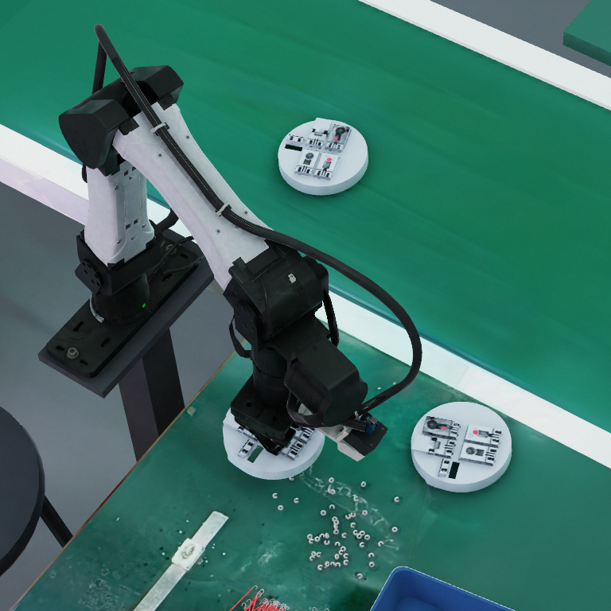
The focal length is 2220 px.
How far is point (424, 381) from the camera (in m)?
2.413
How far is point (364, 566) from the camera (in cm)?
227.8
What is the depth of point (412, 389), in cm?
240.8
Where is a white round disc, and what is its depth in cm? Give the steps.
Position in the image: (312, 173)
Edges: (278, 156), (368, 156)
Size in pixels = 368 − 278 = 90 px
Real size ≈ 10.6 cm
Distance = focal length × real size / size in pixels = 2220 × 10.6 / 90 = 261.5 cm
